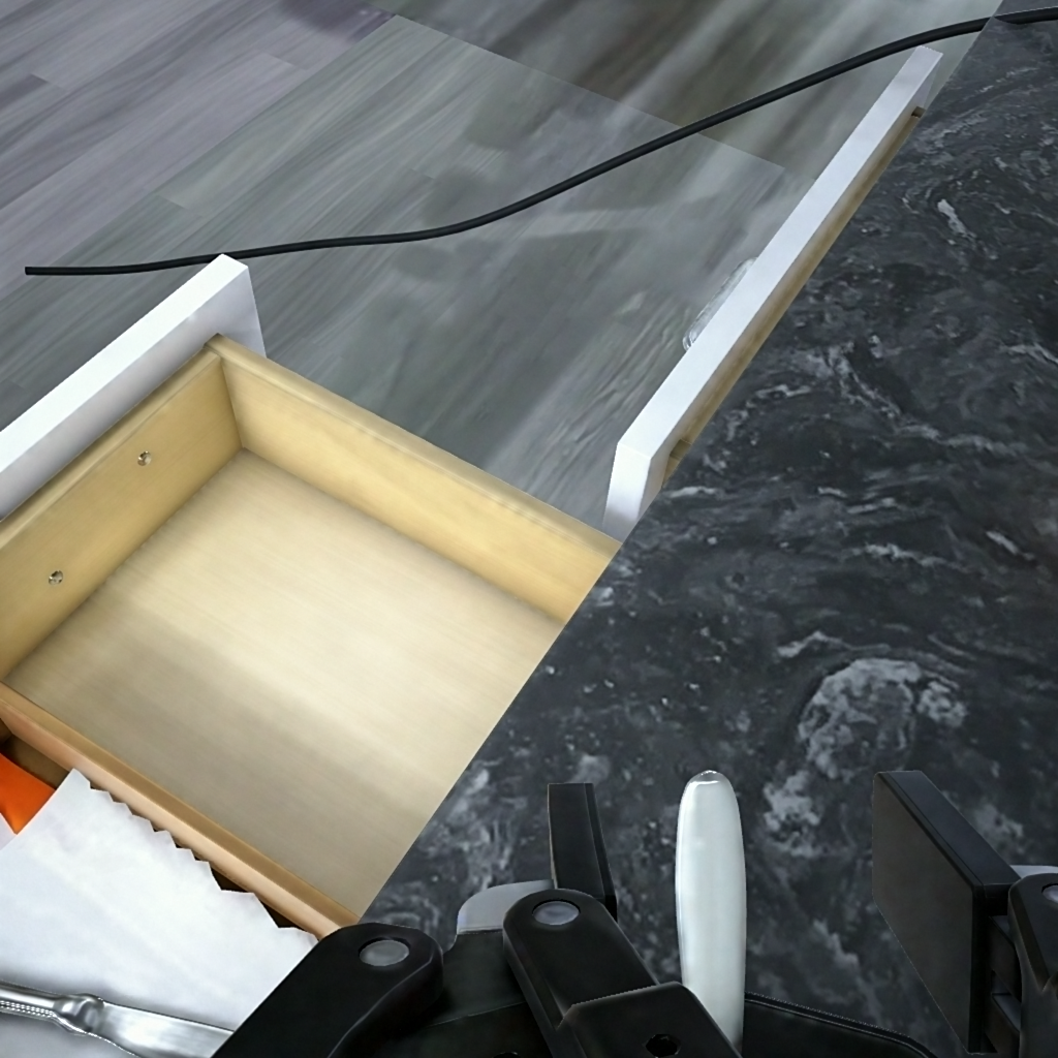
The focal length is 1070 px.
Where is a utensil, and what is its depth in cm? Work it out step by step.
Position in the image: (722, 921)
Opposite edges: (677, 913), (745, 913)
Size in pixels = 745 - 677 = 68 px
Actual size ~ 1.4 cm
Distance = focal length * actual size / size in pixels = 1070 * 1.4 / 68 = 22.0 cm
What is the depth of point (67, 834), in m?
0.48
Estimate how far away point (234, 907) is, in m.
0.46
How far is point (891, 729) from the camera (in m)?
0.38
